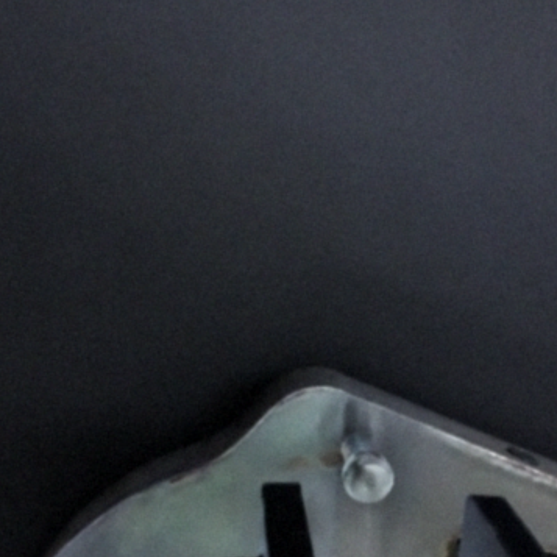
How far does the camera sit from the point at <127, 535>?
approximately 223 millimeters
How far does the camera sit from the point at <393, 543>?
approximately 227 millimeters
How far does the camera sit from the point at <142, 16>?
approximately 223 millimeters
